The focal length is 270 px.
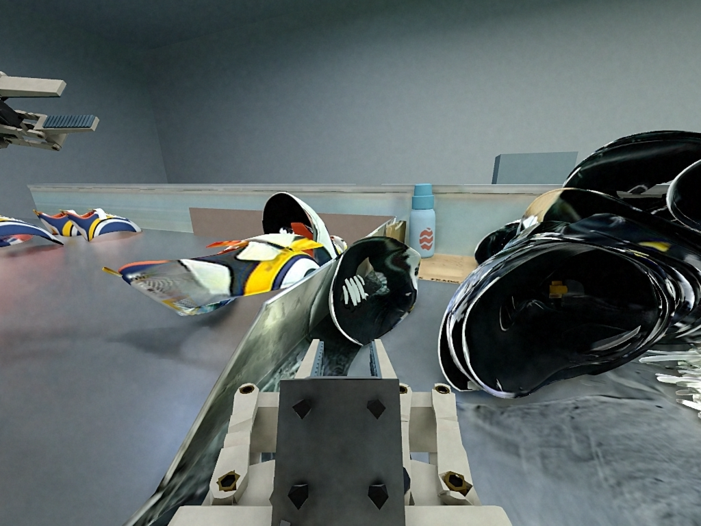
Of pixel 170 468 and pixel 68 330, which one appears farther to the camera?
pixel 68 330

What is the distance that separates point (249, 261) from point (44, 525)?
0.761ft

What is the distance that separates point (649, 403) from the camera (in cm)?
26.9

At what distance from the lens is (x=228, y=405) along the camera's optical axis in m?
0.235

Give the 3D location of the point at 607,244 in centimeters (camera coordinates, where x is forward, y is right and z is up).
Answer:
(30.2, 28.7, 2.0)

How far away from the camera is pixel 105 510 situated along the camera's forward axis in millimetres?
188

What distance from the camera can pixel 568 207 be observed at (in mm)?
326

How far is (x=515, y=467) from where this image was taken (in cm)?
21.2

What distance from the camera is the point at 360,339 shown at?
14.28 inches

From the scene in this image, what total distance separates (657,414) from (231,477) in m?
0.382

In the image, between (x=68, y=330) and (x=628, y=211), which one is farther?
(x=68, y=330)

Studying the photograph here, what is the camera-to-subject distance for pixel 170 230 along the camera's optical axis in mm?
1205

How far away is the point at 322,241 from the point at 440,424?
29.9 cm

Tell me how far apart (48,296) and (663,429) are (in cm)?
92.6

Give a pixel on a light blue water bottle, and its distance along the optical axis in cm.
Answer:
[422,236], 73.0 cm

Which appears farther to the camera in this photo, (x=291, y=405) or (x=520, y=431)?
(x=520, y=431)

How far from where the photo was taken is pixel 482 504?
188mm

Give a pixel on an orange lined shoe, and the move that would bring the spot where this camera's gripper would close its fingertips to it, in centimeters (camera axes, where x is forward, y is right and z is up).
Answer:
(11,229), offset (60.4, -98.3, 15.8)

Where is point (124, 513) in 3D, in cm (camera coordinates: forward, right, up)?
(18.7, -15.6, -17.3)
